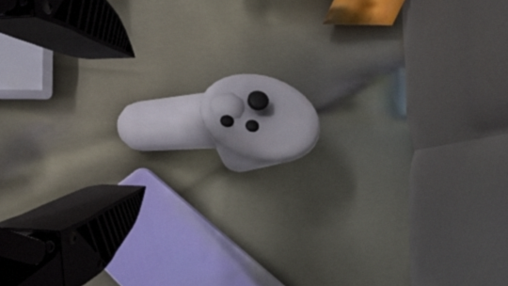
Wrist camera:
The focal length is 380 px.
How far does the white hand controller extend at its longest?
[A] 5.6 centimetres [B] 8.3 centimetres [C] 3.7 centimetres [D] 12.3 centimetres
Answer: D
